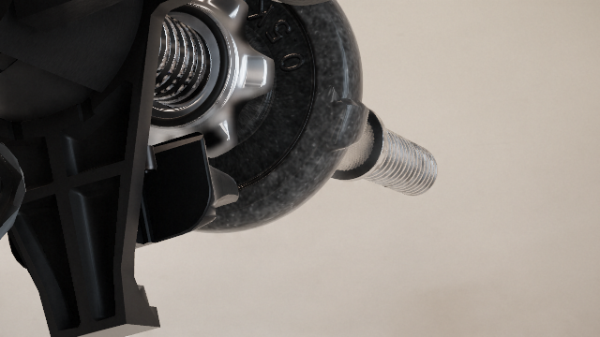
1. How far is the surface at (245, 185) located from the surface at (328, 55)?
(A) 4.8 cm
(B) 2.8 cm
A
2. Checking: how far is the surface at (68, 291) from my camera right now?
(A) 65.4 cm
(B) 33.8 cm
B
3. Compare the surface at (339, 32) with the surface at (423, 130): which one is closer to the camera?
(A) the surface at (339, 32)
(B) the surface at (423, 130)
A
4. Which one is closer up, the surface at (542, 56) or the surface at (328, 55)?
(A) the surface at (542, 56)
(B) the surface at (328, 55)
B
